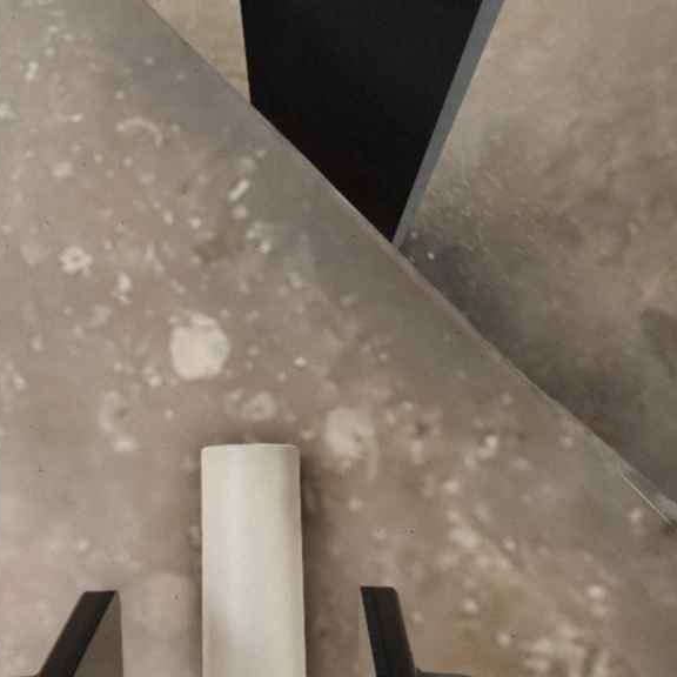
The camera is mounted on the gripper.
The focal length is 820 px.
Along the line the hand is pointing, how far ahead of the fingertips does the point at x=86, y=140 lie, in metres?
about 0.07 m
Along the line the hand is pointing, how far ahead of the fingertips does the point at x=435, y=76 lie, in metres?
about 0.31 m
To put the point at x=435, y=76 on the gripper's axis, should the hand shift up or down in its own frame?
up
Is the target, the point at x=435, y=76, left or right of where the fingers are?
right
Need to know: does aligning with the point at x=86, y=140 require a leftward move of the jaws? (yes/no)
yes
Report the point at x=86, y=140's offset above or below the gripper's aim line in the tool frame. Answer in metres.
up: 0.10 m
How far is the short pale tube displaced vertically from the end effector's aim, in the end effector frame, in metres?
up: 0.02 m
